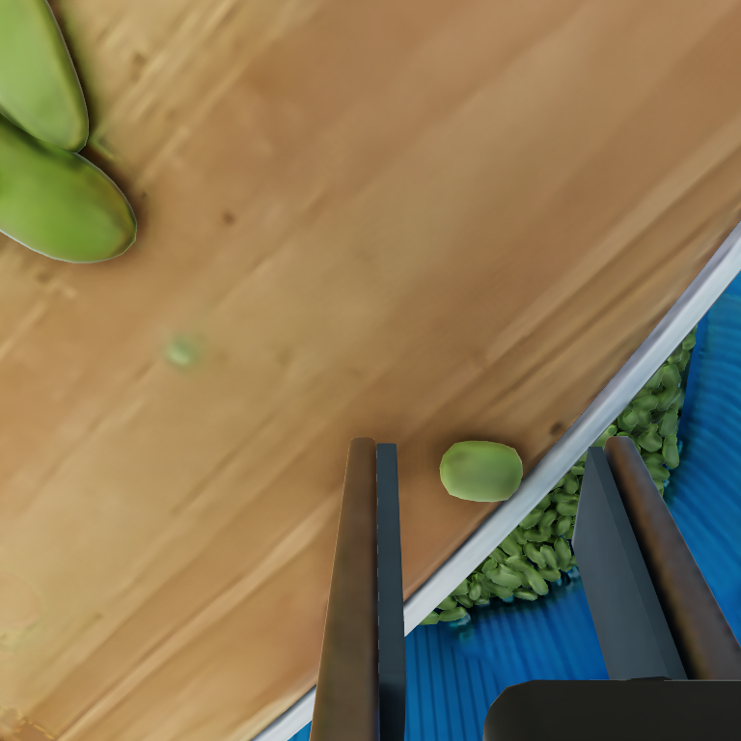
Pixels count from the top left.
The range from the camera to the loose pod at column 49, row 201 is 115 mm.
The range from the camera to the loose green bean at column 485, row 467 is 137 mm.
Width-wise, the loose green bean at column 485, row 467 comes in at 14 mm.
